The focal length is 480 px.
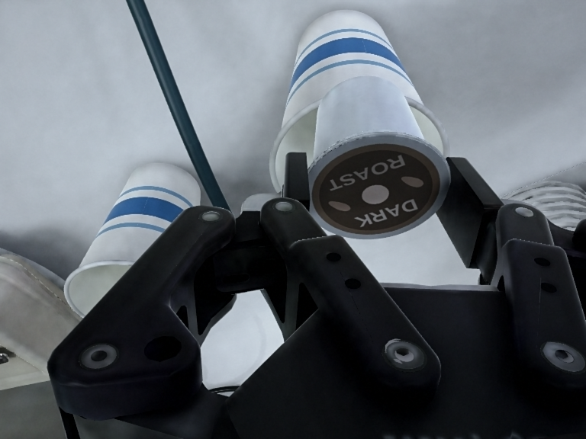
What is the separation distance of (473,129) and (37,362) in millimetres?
417

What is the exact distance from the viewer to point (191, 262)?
0.335ft

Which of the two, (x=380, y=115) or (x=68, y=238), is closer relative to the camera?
(x=380, y=115)

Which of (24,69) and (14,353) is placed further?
(14,353)

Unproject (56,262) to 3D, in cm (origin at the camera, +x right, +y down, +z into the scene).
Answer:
(-23.5, 4.3, 47.8)

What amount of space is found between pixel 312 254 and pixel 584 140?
35.8 centimetres

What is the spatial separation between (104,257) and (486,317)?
0.261 meters

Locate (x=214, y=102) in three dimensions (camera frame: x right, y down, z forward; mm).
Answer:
(-56, -84, 344)

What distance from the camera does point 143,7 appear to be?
0.226 meters

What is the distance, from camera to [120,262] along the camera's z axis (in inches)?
11.56

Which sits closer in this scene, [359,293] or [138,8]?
[359,293]

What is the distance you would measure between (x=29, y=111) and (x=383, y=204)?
0.974 feet

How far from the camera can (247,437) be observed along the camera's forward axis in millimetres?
69

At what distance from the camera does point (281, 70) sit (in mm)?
326

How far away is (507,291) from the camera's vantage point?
9.7cm

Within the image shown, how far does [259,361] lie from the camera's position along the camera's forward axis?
2.085 ft

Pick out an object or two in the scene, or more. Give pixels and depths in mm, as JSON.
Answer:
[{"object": "small plastic coffee pod", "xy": [384, 183], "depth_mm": 158}]

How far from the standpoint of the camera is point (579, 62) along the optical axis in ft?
1.058
